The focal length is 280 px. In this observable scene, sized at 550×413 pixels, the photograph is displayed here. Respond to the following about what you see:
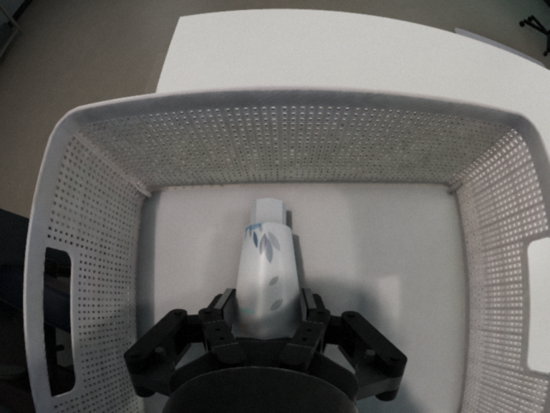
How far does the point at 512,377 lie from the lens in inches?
5.26

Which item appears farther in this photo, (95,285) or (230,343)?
(95,285)

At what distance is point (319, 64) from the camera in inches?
11.52

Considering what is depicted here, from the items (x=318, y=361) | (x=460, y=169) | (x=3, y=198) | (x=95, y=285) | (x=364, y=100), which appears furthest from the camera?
(x=3, y=198)

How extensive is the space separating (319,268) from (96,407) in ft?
0.717

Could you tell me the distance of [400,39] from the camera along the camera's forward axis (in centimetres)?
30.7

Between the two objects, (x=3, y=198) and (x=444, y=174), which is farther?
(x=3, y=198)

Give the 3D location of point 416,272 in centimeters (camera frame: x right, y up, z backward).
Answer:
(13.0, -6.0, -22.7)

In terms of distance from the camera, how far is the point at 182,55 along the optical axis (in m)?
0.302

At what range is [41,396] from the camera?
3.76 inches

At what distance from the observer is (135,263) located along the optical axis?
23.2 cm

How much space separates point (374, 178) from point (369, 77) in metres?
0.136

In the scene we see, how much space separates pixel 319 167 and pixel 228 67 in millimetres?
175

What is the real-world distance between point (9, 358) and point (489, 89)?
1.274 meters

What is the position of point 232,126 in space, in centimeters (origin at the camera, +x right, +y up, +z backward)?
(-2.7, 5.0, -16.8)

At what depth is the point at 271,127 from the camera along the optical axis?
0.554 ft

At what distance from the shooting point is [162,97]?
0.137m
